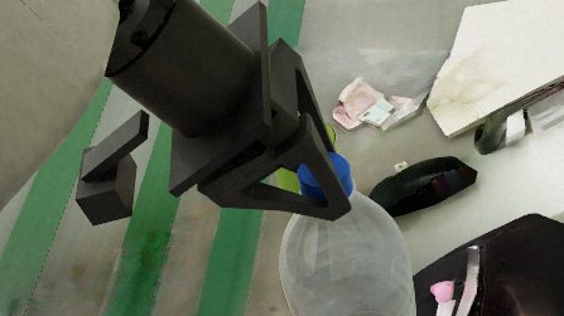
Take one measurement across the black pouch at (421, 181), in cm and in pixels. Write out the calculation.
Real size ~ 4.8 cm
Endpoints: (416, 163), (430, 206)
Size in the image = sqrt((430 - 416)**2 + (206 - 163)**2) = 45 px
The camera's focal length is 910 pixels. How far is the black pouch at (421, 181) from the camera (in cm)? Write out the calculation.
Depth = focal length * real size / size in the image = 910 * 4.8 / 45 = 97.1 cm
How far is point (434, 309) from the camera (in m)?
0.882
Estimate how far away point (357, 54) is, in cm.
119.3
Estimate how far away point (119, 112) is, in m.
1.199
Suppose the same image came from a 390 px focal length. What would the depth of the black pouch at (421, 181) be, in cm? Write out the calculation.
Depth = focal length * real size / size in the image = 390 * 4.8 / 45 = 41.6 cm
